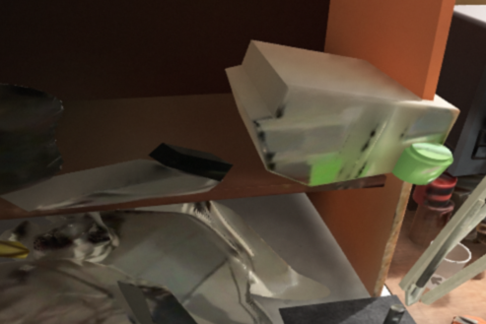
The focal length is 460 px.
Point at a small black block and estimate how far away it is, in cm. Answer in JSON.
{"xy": [207, 162], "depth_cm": 55.1}
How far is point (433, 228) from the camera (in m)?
0.835
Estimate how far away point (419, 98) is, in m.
0.564
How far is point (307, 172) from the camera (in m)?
0.566
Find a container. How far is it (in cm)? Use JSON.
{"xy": [326, 133], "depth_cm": 53.7}
